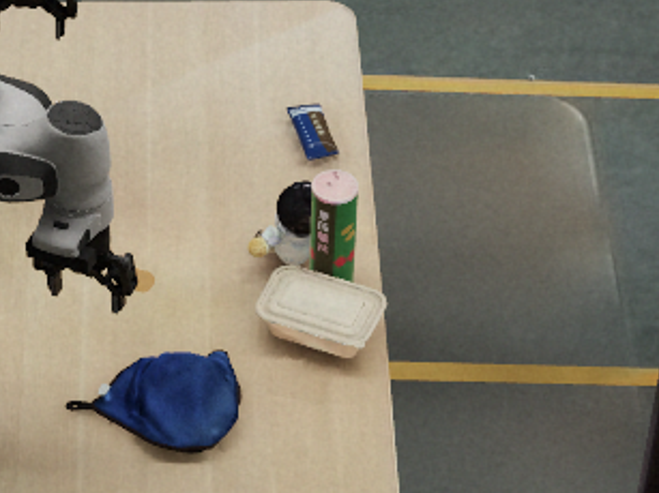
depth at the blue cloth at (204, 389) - 3.73 m
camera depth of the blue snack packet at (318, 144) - 4.17 m
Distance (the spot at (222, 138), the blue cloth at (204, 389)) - 0.62 m
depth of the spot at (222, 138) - 4.22 m
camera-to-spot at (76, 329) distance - 3.90 m
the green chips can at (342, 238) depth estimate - 3.88 m
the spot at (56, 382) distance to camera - 3.82 m
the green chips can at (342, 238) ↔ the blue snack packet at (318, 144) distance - 0.34 m
